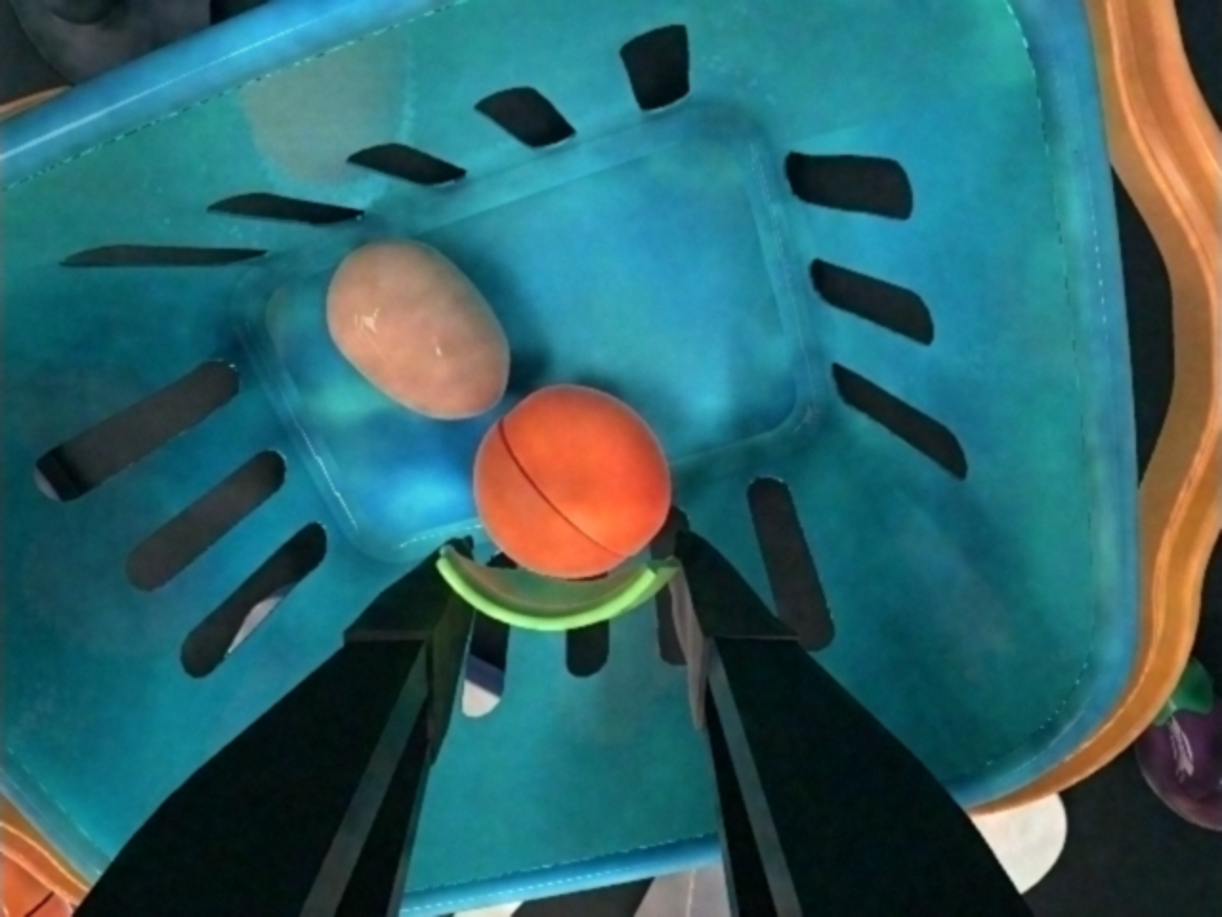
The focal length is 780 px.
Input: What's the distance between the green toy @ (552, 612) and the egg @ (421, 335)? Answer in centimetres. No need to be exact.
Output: around 14 centimetres
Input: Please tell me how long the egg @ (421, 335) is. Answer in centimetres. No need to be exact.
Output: around 6 centimetres
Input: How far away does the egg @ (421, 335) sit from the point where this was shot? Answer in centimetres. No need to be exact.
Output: around 21 centimetres
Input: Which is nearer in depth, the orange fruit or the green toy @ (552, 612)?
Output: the green toy
